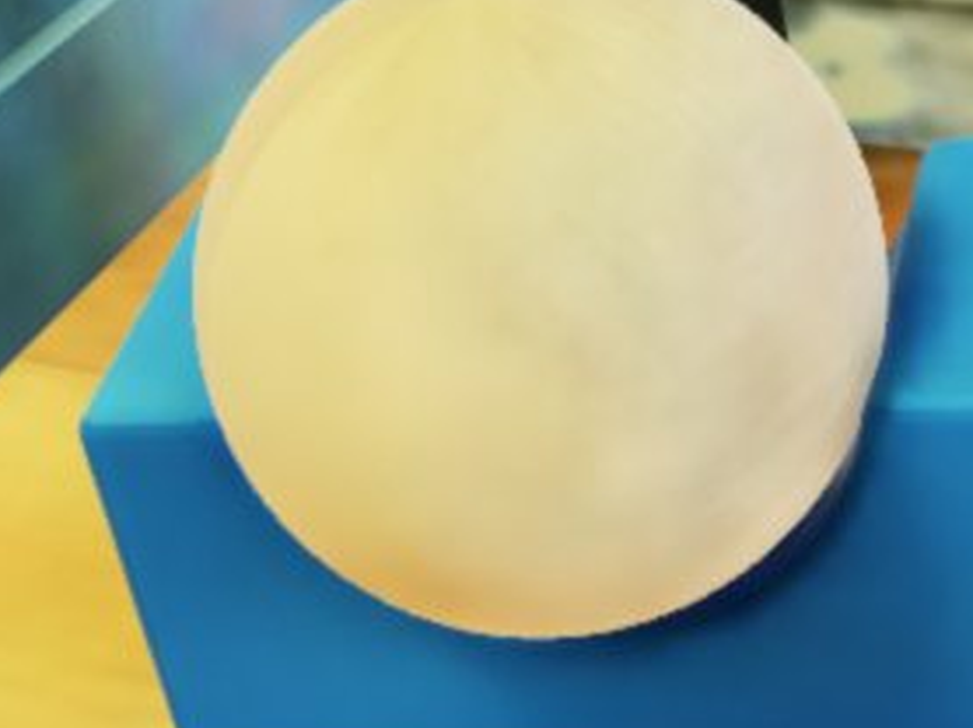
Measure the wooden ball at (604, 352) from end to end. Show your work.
Real span: about 4.0 cm
Opposite edges: (294, 42), (787, 535)
Span in pixels = sqrt((787 - 294)^2 + (535 - 42)^2) = 697 px
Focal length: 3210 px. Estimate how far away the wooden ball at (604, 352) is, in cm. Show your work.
Depth = focal length * real span / span in pixels = 3210 * 4.0 / 697 = 18.4 cm
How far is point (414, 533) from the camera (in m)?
0.18
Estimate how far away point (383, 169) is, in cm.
17.5
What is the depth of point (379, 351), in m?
0.17
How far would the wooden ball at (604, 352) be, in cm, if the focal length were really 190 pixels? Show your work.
Depth = focal length * real span / span in pixels = 190 * 4.0 / 697 = 1.1 cm
